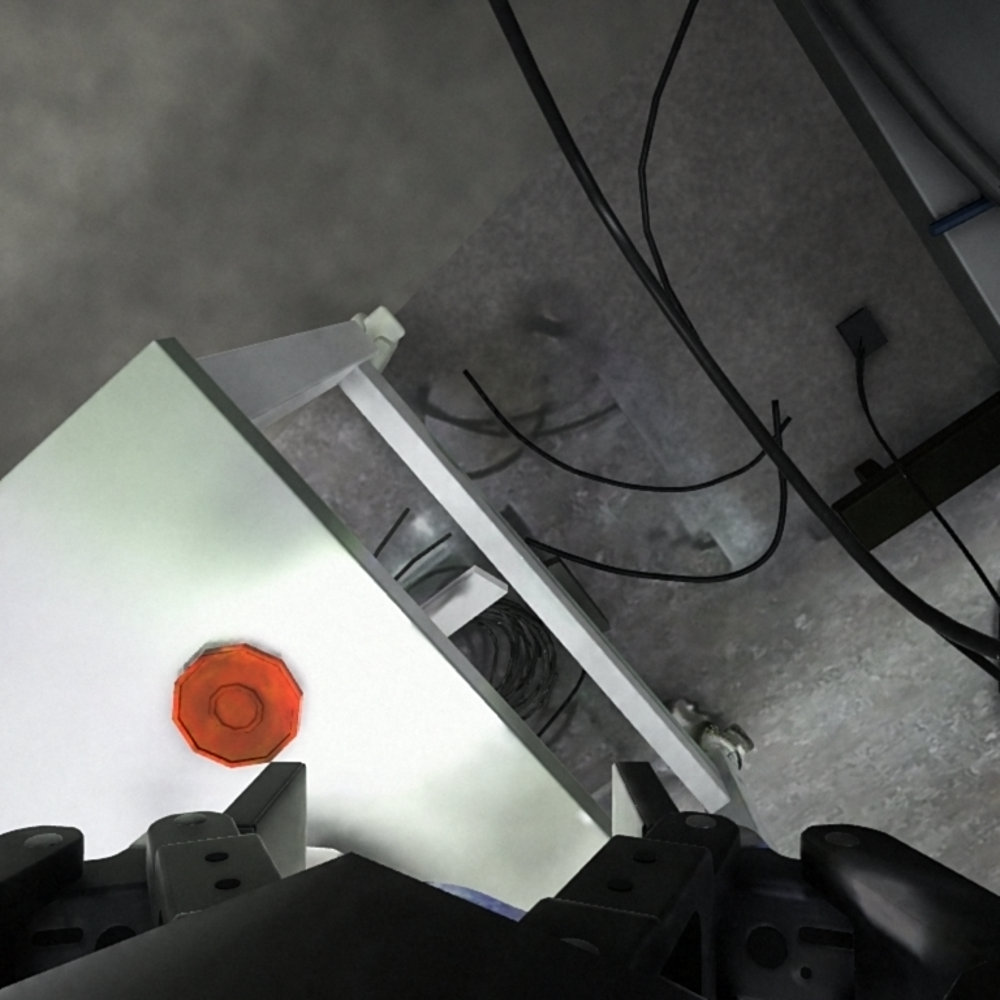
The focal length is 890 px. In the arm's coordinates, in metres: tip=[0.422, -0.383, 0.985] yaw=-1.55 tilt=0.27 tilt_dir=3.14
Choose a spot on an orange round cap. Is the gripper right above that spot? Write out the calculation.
Orange round cap: at (250, 685)
Where the gripper would land: (499, 364)
Error right in the image ≈ -0.115 m
Error up in the image ≈ -0.089 m
Image right, in the arm's axes = (cos(yaw), sin(yaw)) = (cos(-1.55), sin(-1.55)) = (0.021, -1.000)
Image up, in the arm's axes = (-sin(yaw), cos(yaw)) = (1.000, 0.021)
Move = error right × image right + error up × image up = -0.115 × (0.021, -1.000) + (-0.089) × (1.000, 0.021) = (-0.091, 0.113) m
Target = tip + move = (0.422, -0.383) + (-0.091, 0.113) = (0.331, -0.270) m
Distance to move = √((-0.091)² + 0.113²) = 0.145 m
Lined up (within 0.02 m)? 0.145 ≥ 0.02, so no
